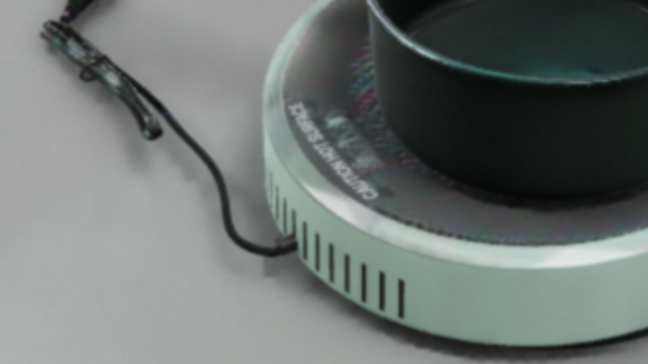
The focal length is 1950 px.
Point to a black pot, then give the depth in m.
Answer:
(477, 8), 1.065 m

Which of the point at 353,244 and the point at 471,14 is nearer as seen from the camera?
the point at 353,244

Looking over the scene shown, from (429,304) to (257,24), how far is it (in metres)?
0.294

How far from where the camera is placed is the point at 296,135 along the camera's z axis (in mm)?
997

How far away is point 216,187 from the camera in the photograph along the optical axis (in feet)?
3.532

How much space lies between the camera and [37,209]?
3.508 ft

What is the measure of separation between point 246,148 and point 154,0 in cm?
15.6

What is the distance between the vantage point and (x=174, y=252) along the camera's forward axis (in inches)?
40.92

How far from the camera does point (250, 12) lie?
1196 mm

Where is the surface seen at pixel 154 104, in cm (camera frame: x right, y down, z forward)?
(-9.5, -4.4, 109.9)

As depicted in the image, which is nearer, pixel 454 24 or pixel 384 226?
pixel 384 226

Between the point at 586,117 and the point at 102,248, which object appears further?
the point at 102,248

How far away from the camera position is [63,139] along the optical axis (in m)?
1.113

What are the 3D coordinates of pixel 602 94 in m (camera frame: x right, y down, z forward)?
(0.127, -0.040, 0.895)

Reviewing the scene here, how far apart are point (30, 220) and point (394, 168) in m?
0.215

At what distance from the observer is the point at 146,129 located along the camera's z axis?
107.2 cm

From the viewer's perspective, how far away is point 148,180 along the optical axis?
108.4 cm

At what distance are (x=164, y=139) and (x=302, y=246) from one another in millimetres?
146
